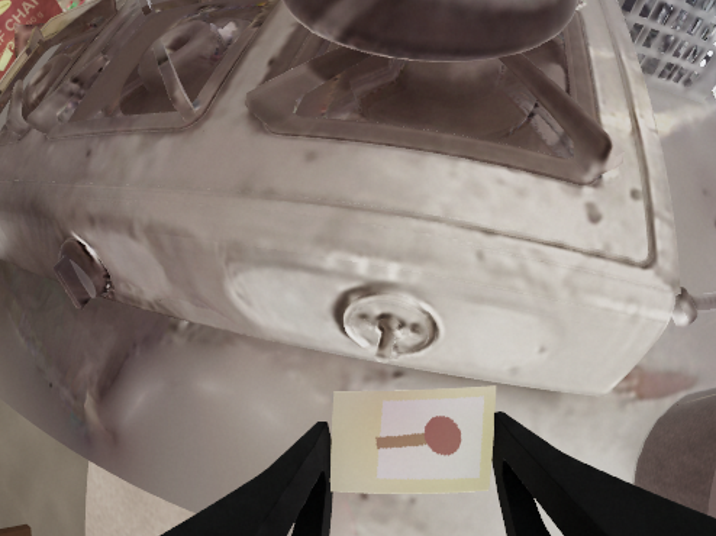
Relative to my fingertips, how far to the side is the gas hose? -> Right: 19.2 cm.
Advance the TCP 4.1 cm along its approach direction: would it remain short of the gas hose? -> Yes.
